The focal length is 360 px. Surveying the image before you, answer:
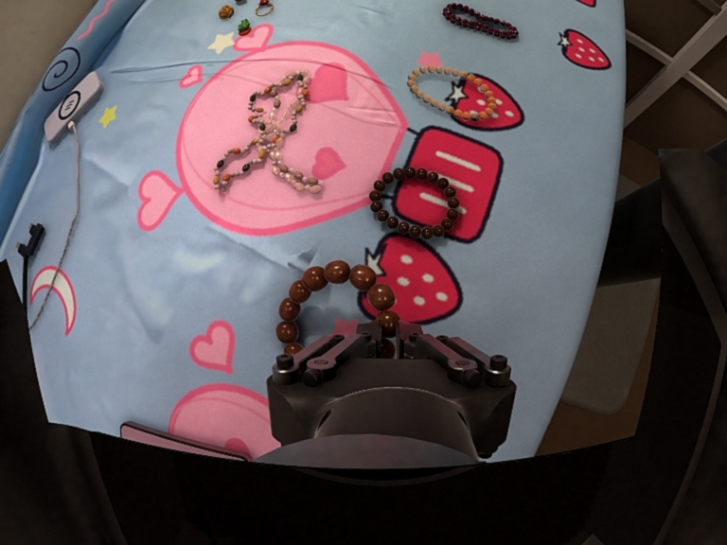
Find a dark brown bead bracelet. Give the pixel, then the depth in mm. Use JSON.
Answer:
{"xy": [453, 213], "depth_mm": 274}

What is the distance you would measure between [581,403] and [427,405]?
77.2 cm

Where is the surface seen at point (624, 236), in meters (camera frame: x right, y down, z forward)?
(0.345, -0.048, 0.393)

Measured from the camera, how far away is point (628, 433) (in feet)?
2.855

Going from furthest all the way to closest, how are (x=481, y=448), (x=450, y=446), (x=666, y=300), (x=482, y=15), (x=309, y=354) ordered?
(x=482, y=15)
(x=309, y=354)
(x=481, y=448)
(x=450, y=446)
(x=666, y=300)

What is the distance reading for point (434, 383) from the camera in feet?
0.413

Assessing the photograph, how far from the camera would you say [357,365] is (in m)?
0.142

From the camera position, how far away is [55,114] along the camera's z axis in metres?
0.324

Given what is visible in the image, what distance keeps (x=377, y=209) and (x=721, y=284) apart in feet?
0.890

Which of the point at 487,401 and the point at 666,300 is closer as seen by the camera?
the point at 666,300

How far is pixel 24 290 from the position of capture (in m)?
0.301

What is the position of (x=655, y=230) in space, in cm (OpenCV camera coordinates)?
(34.2, -4.9, 32.7)

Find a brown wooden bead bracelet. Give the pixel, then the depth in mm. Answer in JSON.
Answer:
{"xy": [300, 290], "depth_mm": 255}

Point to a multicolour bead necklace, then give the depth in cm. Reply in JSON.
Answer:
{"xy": [256, 93], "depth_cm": 30.7}

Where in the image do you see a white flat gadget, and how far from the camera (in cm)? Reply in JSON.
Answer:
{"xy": [72, 108], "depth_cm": 32.1}

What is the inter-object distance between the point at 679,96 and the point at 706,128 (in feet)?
0.534

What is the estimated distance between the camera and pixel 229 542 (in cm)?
1.6

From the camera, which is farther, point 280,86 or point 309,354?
point 280,86

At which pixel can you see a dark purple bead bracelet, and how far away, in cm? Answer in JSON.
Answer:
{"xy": [447, 13], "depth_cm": 30.2}

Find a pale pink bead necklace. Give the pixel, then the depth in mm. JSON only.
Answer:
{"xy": [276, 153], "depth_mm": 296}

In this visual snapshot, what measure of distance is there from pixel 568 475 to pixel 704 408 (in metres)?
0.010

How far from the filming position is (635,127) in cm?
91.6

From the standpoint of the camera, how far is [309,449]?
0.167 ft
